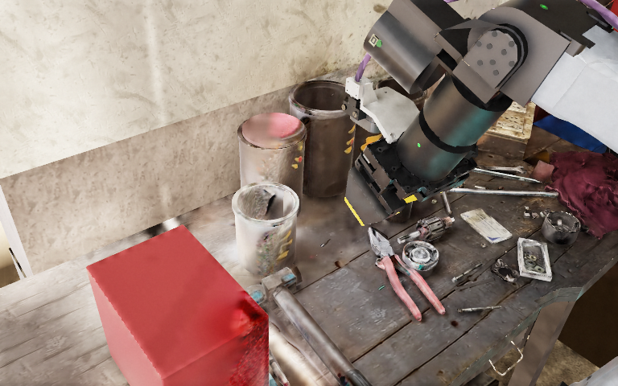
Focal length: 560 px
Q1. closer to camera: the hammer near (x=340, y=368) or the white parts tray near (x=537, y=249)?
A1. The hammer.

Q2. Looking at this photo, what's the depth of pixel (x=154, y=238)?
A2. 71 cm.

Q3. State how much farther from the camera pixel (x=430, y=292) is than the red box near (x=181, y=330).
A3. 27 cm.

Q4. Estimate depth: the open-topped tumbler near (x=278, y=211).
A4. 93 cm.

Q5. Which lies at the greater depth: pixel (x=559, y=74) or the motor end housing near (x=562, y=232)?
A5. The motor end housing near (x=562, y=232).

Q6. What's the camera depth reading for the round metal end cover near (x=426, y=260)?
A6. 90 cm.

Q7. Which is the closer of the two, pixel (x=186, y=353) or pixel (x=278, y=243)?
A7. Pixel (x=186, y=353).

